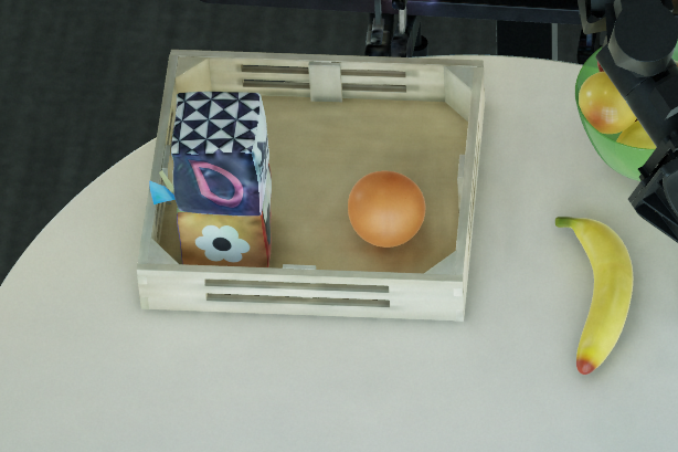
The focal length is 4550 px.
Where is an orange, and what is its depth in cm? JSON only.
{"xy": [398, 214], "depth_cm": 419.6}
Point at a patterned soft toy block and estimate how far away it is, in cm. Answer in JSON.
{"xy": [201, 149], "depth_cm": 410.4}
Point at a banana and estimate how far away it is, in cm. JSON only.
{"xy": [606, 326], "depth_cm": 414.2}
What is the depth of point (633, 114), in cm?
424.6
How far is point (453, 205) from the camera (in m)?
4.279
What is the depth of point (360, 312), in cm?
418.8
